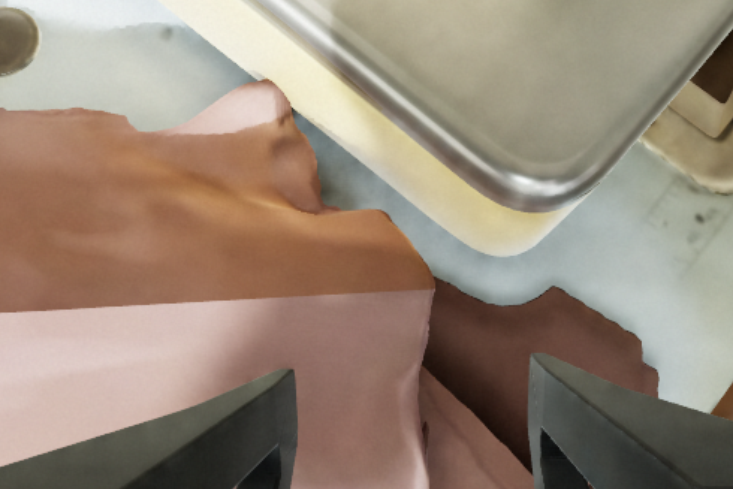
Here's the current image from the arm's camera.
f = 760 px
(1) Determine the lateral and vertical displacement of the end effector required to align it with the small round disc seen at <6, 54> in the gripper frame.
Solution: Left 13.4 cm; up 4.4 cm.
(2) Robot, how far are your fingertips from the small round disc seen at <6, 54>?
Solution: 19.1 cm.
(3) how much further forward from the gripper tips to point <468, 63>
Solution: 2.7 cm.
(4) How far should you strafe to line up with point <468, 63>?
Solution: Right 1.0 cm.
